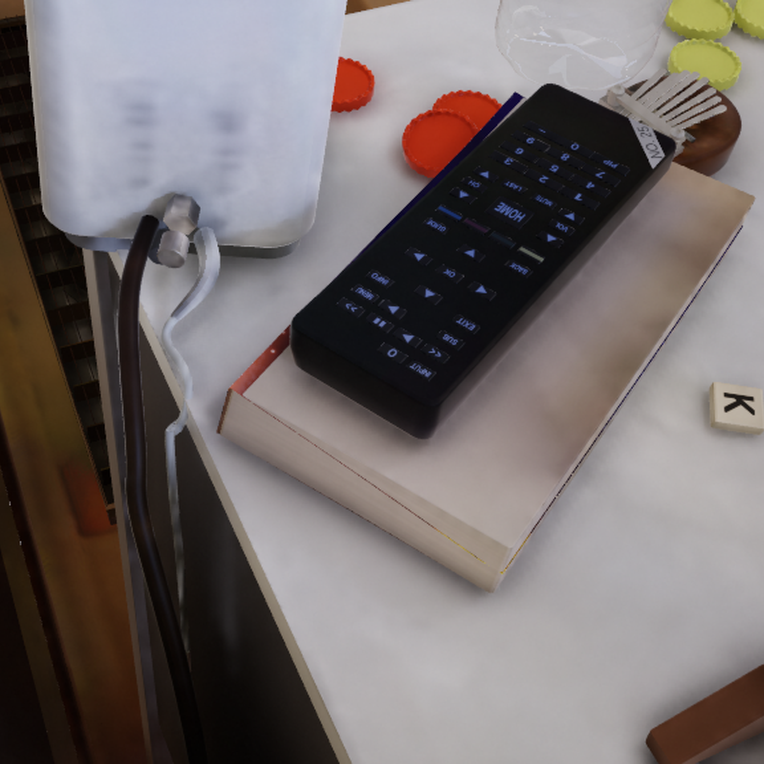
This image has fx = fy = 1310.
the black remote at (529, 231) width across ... 0.058m
